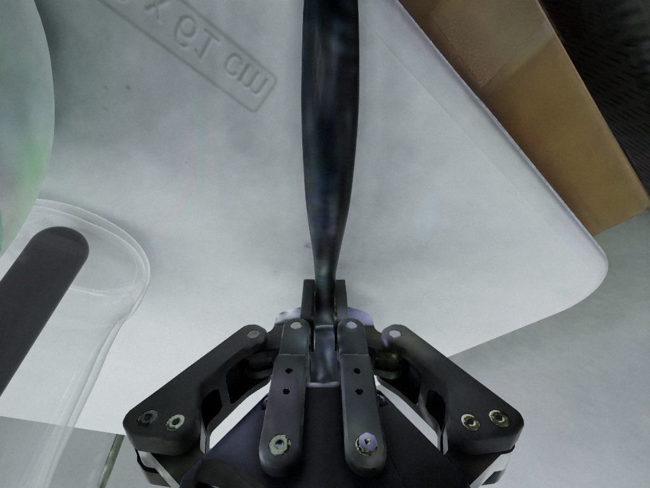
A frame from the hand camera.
Where along the depth axis is the point at (x=236, y=452), counting from the camera in cm?
9.5 centimetres
Find which of the point at (x=543, y=406) and the point at (x=306, y=74) lies farther from the camera.
The point at (x=543, y=406)
Which of the point at (x=75, y=431) and the point at (x=336, y=28) is at the front, depth-wise?
The point at (x=336, y=28)
What's the depth of the point at (x=500, y=419) in this frame in cm?
10.2 centimetres
